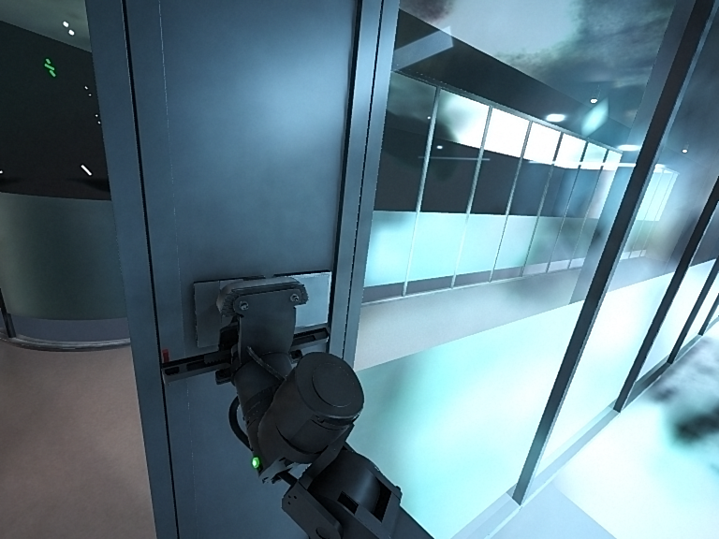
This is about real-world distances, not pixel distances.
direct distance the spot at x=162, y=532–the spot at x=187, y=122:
56.4cm
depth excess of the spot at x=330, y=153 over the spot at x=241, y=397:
12.7cm
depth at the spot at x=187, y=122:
31.5cm
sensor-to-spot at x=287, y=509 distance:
24.2cm
